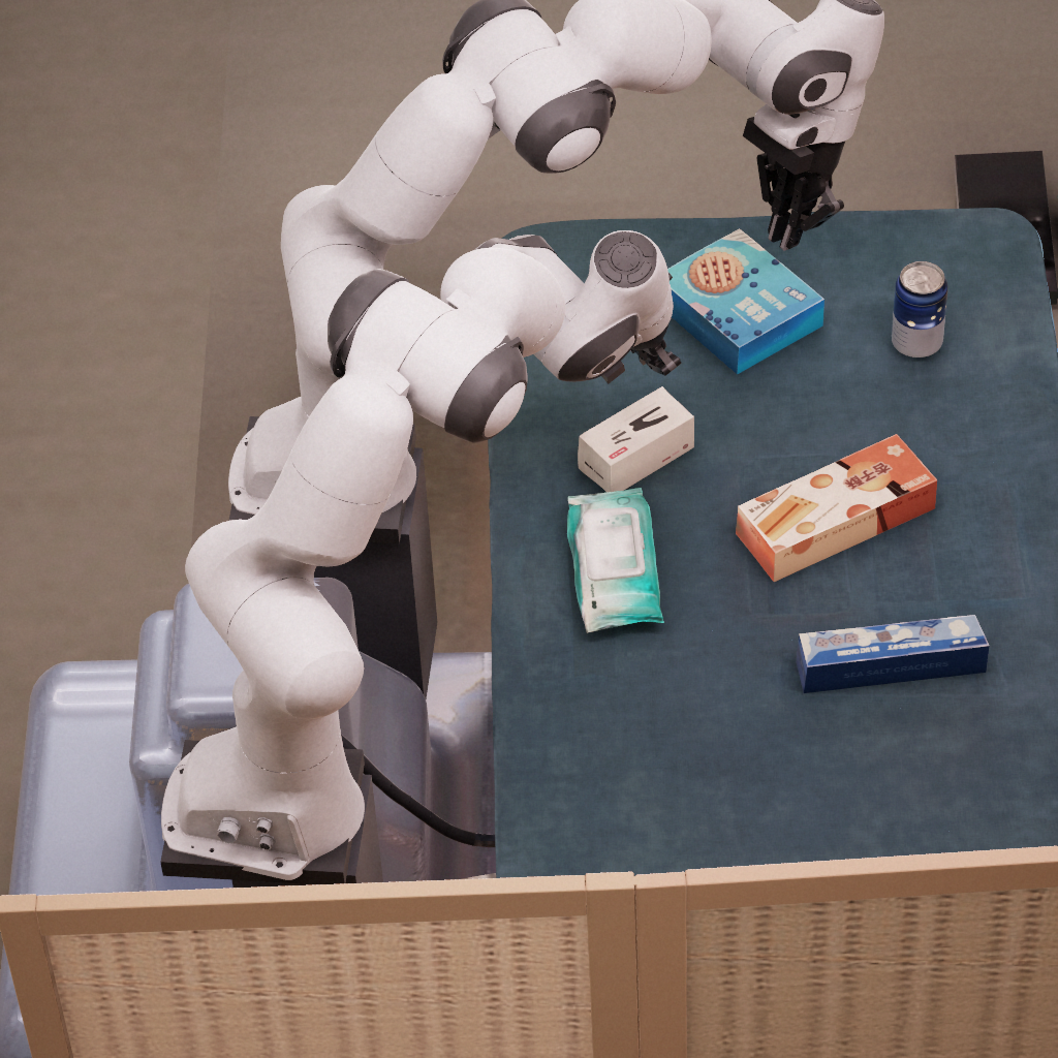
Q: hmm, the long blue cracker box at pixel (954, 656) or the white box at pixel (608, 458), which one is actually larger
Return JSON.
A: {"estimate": "long blue cracker box"}
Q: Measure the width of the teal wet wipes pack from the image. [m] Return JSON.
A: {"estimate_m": 0.1}
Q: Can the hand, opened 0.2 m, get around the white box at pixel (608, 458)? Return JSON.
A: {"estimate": true}
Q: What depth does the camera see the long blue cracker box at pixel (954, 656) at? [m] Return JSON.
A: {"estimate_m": 4.2}
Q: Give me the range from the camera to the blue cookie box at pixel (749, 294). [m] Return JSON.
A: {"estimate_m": 4.6}
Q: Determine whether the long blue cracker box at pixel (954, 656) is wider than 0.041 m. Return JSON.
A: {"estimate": true}
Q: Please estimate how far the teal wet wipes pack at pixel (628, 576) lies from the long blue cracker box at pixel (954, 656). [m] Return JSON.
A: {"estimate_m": 0.4}
